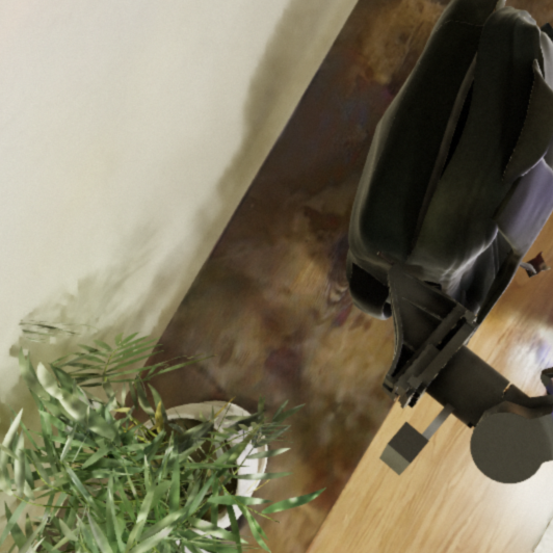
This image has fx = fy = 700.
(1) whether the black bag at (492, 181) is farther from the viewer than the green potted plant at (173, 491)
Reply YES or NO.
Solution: NO
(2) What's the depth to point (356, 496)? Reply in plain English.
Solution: The z-distance from the camera to point (356, 496) is 1.755 m.
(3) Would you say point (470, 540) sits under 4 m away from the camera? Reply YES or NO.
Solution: YES
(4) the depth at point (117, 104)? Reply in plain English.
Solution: Measured from the camera, point (117, 104) is 0.657 m away.
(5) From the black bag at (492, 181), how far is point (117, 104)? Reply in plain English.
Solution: Measured in 3D, the distance from the black bag at (492, 181) to point (117, 104) is 0.341 m.
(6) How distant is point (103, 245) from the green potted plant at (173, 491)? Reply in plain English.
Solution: The direct distance between the green potted plant at (173, 491) and point (103, 245) works out to 0.277 m.
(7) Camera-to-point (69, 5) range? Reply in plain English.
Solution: The camera is separated from point (69, 5) by 0.526 m.
